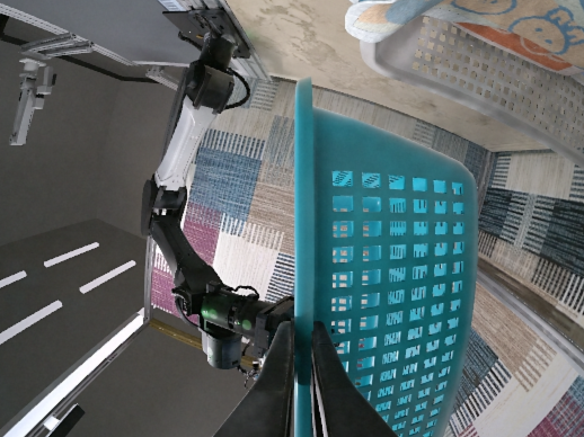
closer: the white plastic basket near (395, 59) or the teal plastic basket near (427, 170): the teal plastic basket
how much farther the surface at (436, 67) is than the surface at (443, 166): 89 mm
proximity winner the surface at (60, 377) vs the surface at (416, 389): the surface at (416, 389)
